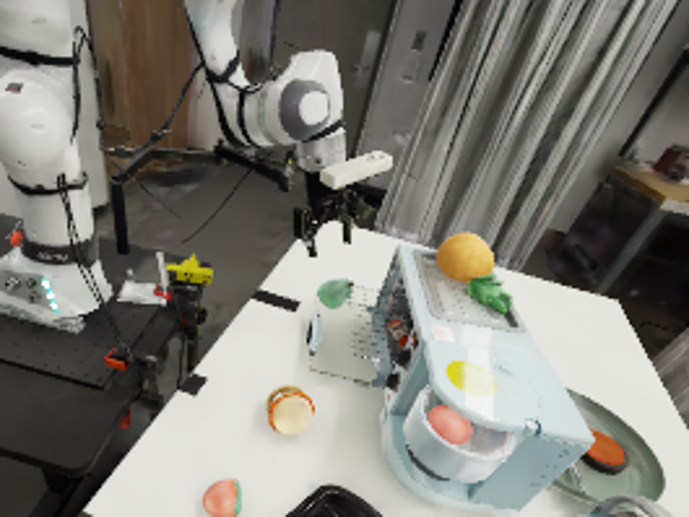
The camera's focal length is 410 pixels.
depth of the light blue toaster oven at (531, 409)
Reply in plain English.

Around 0.544 metres.

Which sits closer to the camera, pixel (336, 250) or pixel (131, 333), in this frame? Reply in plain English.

That would be pixel (131, 333).

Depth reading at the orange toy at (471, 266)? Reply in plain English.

I'd say 0.777 metres.

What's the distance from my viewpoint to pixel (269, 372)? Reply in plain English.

0.745 metres, roughly.

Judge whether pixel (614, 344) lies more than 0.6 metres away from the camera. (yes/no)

yes

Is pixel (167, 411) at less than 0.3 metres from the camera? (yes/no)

no

